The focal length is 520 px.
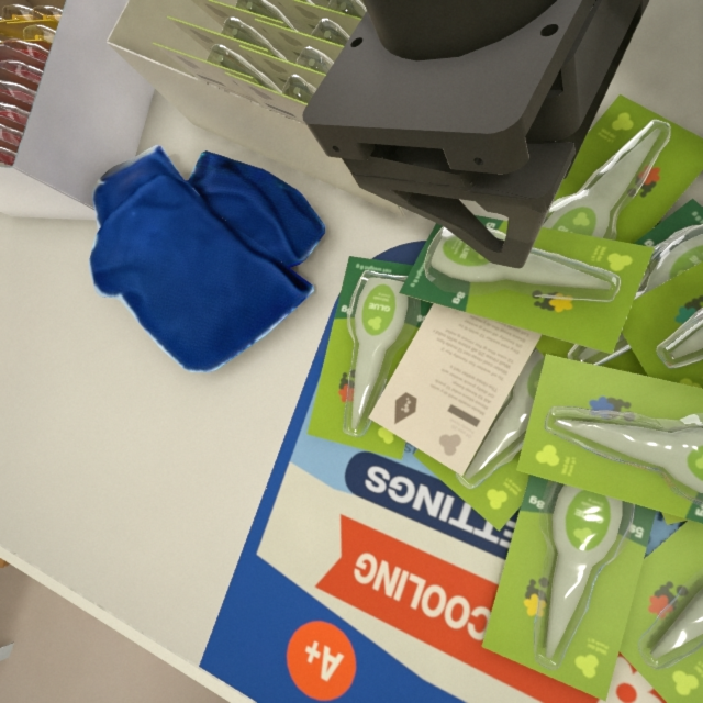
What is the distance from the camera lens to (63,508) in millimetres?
364

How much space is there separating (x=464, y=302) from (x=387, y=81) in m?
0.15

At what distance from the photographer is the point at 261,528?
1.044 feet

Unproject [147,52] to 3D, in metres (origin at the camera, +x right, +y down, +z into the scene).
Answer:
(-0.126, -0.185, 0.319)

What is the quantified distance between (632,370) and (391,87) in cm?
19.4

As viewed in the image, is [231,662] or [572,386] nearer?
[572,386]

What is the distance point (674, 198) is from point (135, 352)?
34.6 centimetres

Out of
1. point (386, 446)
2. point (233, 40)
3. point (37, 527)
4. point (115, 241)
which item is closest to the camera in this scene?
point (233, 40)

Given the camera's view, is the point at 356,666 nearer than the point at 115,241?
Yes

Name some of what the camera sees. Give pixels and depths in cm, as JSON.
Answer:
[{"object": "blue towel", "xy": [245, 223], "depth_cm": 31.3}, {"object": "green glue packet", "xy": [613, 413], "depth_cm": 24.0}]

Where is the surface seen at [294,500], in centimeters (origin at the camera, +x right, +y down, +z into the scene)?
(-3.4, 9.1, 31.5)

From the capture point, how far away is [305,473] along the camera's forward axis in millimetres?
315

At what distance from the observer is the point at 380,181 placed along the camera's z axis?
16.4 cm

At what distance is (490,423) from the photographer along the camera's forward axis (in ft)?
0.86

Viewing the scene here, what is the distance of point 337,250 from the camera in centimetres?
32.9

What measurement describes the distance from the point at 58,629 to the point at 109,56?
146.1 cm

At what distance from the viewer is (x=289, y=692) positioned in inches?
11.80

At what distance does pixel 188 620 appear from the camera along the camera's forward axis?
1.065ft
